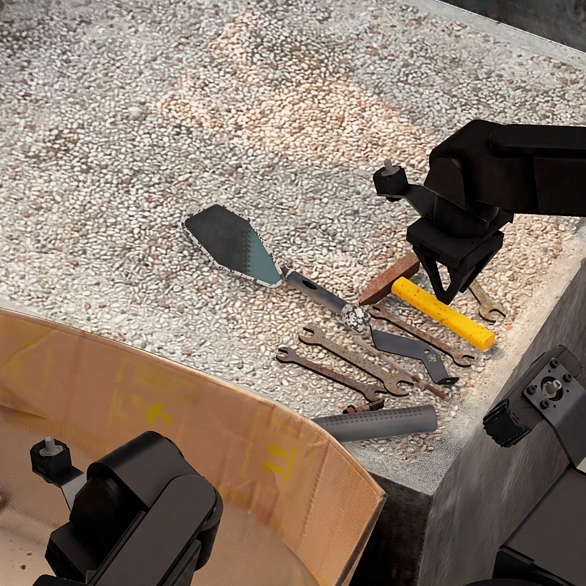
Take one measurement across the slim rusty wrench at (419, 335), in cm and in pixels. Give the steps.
Physical size ~ 10.4 cm
Edges: (376, 313), (462, 358)
Size in pixels = sqrt((462 - 376)**2 + (358 - 313)**2) = 97 px
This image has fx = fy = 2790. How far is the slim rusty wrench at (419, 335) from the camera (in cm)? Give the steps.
Distance from the camera = focal length * physical size / size in pixels = 2790 * 10.4 / 97 = 299.1 cm
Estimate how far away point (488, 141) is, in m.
2.715
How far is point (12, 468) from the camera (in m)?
2.880
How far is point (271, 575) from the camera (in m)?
2.781
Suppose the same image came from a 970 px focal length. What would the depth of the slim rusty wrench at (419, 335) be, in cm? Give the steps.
Distance from the camera = focal length * physical size / size in pixels = 970 * 10.4 / 97 = 104.0 cm
